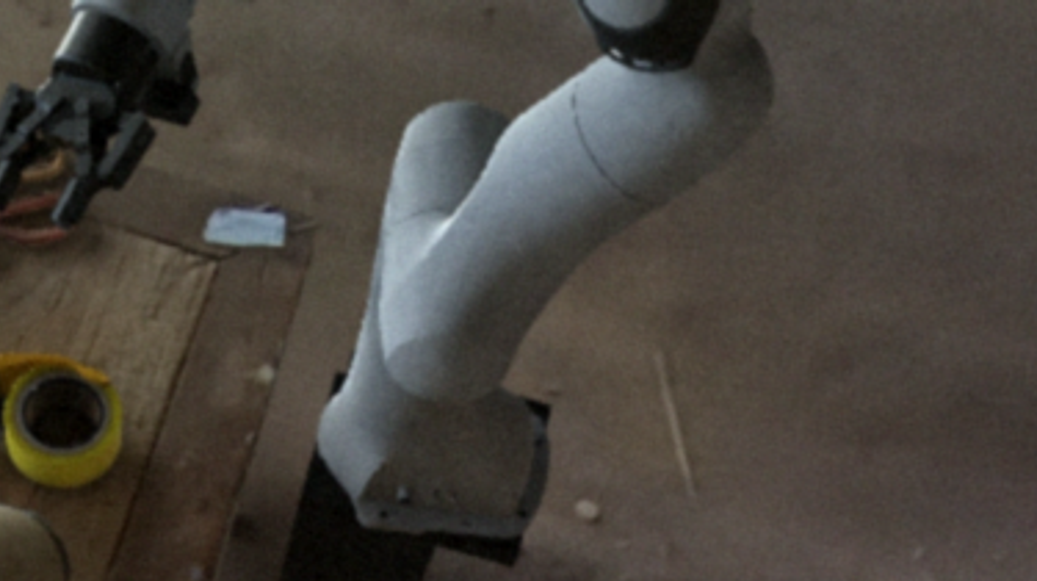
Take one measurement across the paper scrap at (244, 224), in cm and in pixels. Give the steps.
Real size ≈ 8.5 cm
Edge pixels: (205, 224), (287, 224)
Size in pixels = 287 − 205 = 82 px
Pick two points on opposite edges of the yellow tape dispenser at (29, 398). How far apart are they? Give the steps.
Real size ≈ 10.8 cm
Edge pixels: (19, 469), (36, 354)
Size in pixels = √((36 − 19)² + (469 − 354)²) = 116 px
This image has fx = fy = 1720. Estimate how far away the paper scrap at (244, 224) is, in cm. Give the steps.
Distance from the camera = focal length × real size / size in pixels = 1720 × 8.5 / 82 = 178.3 cm
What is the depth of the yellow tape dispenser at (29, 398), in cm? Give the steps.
Distance from the camera = focal length × real size / size in pixels = 1720 × 10.8 / 116 = 160.1 cm
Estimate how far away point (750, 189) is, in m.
2.69
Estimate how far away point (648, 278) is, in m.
2.59
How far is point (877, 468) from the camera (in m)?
2.48
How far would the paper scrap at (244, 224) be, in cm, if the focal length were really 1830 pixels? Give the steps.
Distance from the camera = focal length × real size / size in pixels = 1830 × 8.5 / 82 = 189.7 cm
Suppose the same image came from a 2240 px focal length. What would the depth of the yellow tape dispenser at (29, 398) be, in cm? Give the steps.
Distance from the camera = focal length × real size / size in pixels = 2240 × 10.8 / 116 = 208.6 cm
